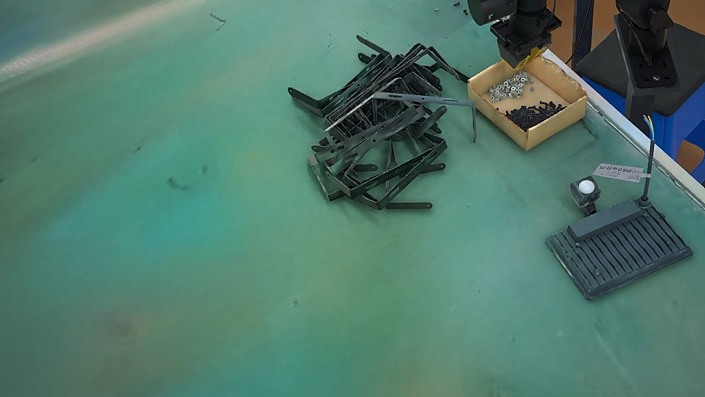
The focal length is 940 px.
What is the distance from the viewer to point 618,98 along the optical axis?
2.06m

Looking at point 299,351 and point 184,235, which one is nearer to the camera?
point 299,351

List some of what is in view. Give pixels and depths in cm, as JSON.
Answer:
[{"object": "tan cardboard box", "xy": [551, 79], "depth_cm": 166.9}, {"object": "black ribbed panel", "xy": [588, 243], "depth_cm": 143.5}, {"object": "dark grey bracket", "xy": [367, 143], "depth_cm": 157.2}]

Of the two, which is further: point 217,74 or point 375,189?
point 217,74

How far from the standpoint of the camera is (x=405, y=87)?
1.67 m

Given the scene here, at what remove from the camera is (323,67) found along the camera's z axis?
1.81 m

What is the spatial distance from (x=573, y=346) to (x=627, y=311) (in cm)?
10.0

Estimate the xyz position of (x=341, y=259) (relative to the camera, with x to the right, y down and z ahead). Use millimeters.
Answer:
(-17, 98, 1507)

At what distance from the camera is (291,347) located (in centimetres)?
141.5

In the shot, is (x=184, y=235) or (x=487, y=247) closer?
(x=487, y=247)

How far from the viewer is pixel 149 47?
1.92 meters

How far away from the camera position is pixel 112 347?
4.794 feet

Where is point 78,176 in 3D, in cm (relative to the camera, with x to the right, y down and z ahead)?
(-49.9, -4.1, 171.4)

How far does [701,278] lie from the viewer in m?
1.39

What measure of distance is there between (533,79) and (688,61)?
0.53 meters

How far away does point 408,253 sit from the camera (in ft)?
4.91

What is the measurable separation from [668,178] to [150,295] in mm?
858

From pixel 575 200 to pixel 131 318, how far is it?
725 mm
